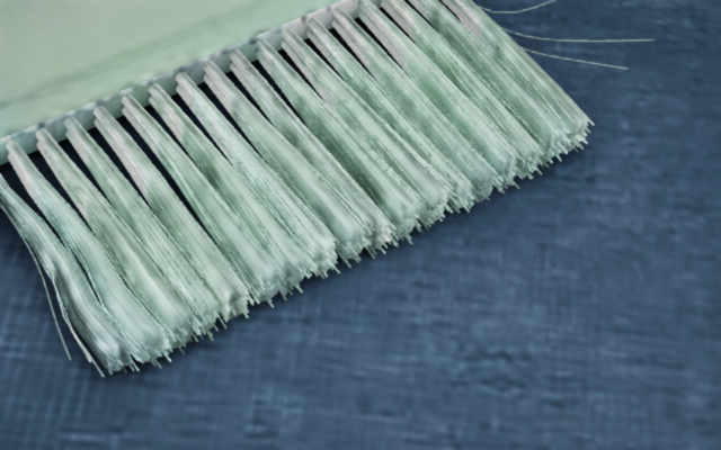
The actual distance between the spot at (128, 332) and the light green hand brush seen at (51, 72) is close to 7.1cm.
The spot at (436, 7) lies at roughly 39.6cm from the camera.
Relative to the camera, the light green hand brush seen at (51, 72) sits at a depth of 37.2cm.
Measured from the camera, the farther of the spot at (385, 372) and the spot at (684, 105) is the spot at (684, 105).
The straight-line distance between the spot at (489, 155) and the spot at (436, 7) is 4.7cm.
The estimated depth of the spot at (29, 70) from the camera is 37.2cm.
